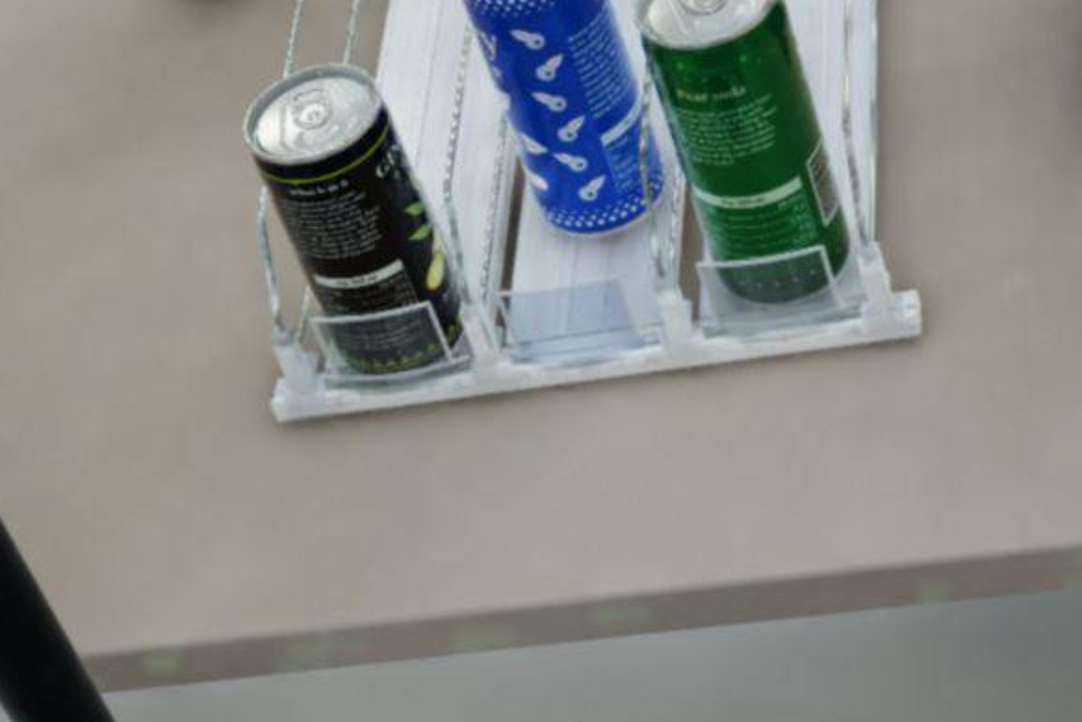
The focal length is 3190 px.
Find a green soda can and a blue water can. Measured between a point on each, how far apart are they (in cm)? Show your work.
Green soda can: at (721, 108), depth ≈ 110.6 cm
Blue water can: at (531, 4), depth ≈ 115.0 cm
Offset in the image plane ≈ 7.6 cm
Depth offset = 115.0 − 110.6 = 4.4 cm
Distance = √(offset in the image plane² + depth offset²) = √(7.6² + 4.4²) = 8.8 cm
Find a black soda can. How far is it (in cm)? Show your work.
Location: (360, 260)
Edges: (296, 72), (391, 309)
Size in pixels = √((391 − 296)² + (309 − 72)²) = 255 px
Physical size ≈ 9.4 cm
Depth = focal length × physical size / size in pixels = 3190 × 9.4 / 255 = 117.6 cm
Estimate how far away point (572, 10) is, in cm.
115.7
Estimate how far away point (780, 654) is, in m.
2.271
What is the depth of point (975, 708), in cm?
218.9
